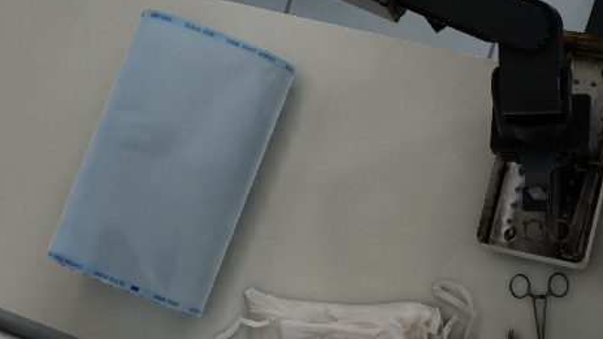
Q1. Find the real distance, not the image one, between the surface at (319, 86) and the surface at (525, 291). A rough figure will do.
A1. 0.4 m.

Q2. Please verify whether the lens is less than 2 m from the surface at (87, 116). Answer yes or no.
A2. Yes.

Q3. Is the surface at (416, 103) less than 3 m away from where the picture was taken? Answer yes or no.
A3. Yes.

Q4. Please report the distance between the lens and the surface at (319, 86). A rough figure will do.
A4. 1.5 m.

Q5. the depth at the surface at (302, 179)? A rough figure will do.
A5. 1.5 m.

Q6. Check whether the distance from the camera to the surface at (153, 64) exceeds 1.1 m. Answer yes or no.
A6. Yes.

